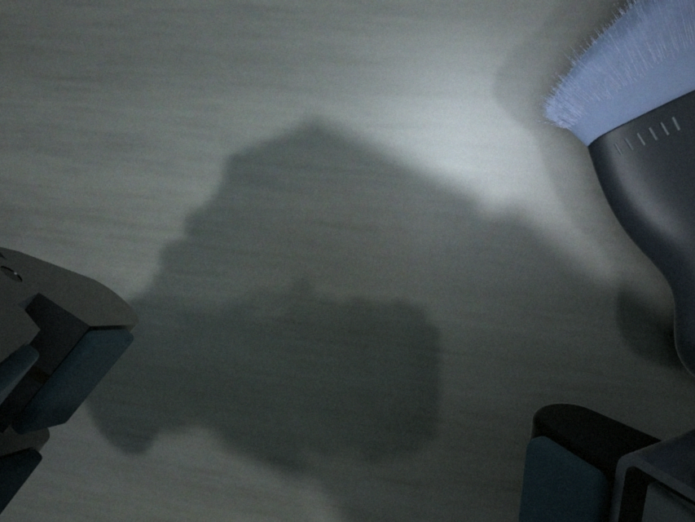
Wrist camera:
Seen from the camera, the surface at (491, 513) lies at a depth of 224 mm.
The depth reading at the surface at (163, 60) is 221 mm.
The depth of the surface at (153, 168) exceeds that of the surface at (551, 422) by 72 mm.
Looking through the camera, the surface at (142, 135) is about 228 mm away.
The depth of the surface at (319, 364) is 228 mm.
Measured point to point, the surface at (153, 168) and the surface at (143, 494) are 105 mm apart.
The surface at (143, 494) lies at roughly 253 mm from the camera.
